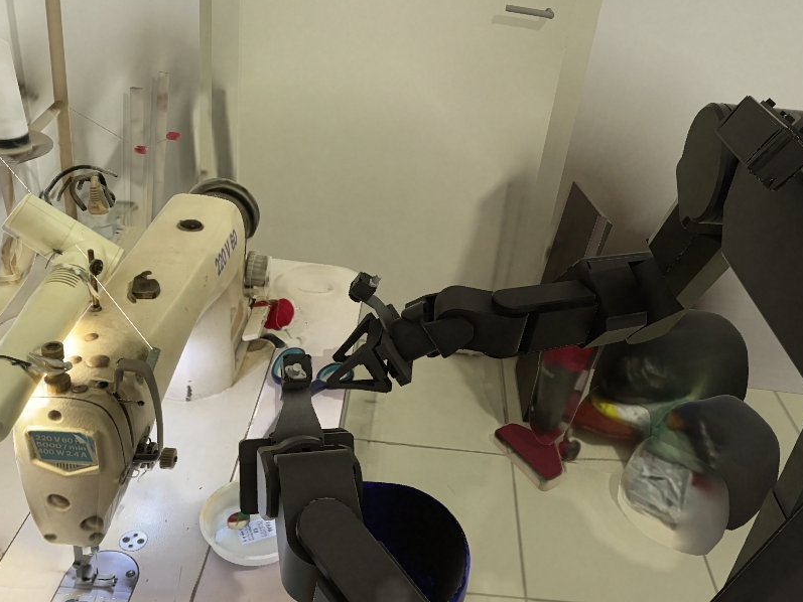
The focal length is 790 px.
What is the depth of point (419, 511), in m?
1.554
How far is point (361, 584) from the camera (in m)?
0.540
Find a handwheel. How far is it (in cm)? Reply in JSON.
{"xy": [239, 195], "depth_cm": 101.0}
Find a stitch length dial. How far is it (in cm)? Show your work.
Position in the image: (251, 287)
Edge pixels: (254, 294), (260, 254)
Apparent size = √((260 - 254)² + (294 - 254)²) = 40 px
Actual size ≈ 5.0 cm
Distance from the camera = focal length · actual size / apparent size = 790 · 5.0 / 40 = 98.8 cm
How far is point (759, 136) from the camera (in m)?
0.549
